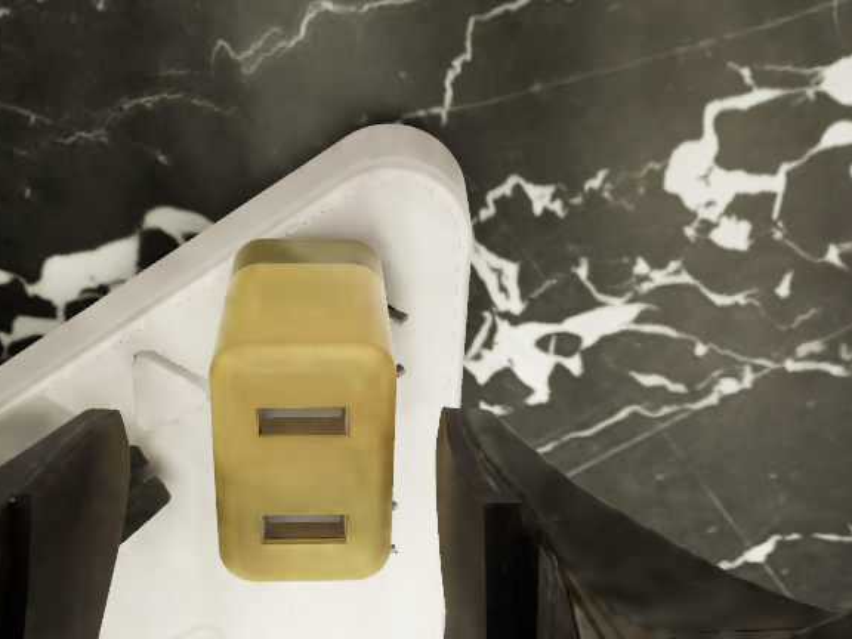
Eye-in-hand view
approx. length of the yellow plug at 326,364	6 cm
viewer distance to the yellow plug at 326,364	14 cm
